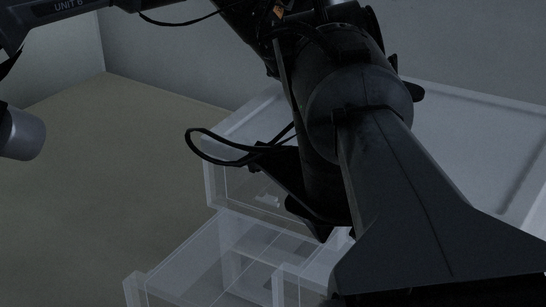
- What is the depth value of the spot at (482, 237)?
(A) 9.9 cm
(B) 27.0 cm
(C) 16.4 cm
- (B) 27.0 cm
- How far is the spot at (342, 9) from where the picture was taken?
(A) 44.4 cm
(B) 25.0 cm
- (A) 44.4 cm
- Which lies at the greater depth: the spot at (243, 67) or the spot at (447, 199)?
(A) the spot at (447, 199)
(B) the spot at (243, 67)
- (B) the spot at (243, 67)
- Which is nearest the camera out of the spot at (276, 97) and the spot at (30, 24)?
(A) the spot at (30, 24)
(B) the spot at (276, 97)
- (A) the spot at (30, 24)
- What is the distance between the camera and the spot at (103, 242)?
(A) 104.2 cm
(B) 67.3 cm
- (A) 104.2 cm
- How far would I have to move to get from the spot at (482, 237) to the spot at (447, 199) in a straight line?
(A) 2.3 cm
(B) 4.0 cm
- (A) 2.3 cm
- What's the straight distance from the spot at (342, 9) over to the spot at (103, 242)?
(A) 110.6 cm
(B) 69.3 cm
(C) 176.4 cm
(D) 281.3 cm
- (B) 69.3 cm
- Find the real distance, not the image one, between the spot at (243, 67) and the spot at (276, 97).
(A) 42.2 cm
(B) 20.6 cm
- (A) 42.2 cm
